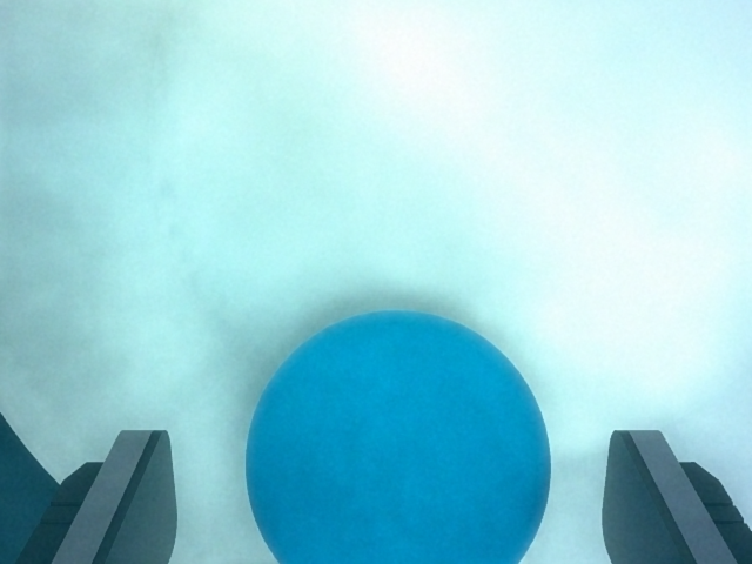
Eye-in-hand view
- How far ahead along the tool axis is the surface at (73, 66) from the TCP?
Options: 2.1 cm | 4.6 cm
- 2.1 cm
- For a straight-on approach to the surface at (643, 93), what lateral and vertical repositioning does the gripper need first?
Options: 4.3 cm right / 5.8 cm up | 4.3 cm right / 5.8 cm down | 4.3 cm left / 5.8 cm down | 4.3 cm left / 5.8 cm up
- 4.3 cm right / 5.8 cm up
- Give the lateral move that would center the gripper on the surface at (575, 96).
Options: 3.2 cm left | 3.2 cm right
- 3.2 cm right
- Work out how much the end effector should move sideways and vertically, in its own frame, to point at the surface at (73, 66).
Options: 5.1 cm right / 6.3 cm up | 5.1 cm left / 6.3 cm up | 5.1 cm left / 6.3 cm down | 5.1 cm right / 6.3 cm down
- 5.1 cm left / 6.3 cm up
